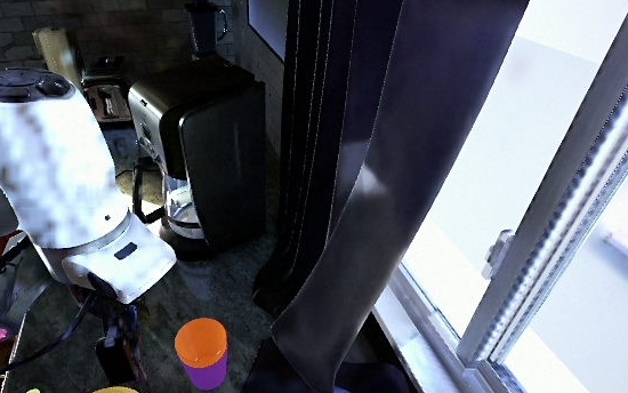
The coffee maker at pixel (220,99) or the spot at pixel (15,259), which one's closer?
the spot at pixel (15,259)
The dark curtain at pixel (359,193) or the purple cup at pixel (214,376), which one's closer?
the dark curtain
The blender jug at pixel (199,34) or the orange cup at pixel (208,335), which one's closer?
the orange cup
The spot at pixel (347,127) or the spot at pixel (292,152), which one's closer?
the spot at pixel (347,127)
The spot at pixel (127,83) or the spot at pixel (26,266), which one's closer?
the spot at pixel (26,266)
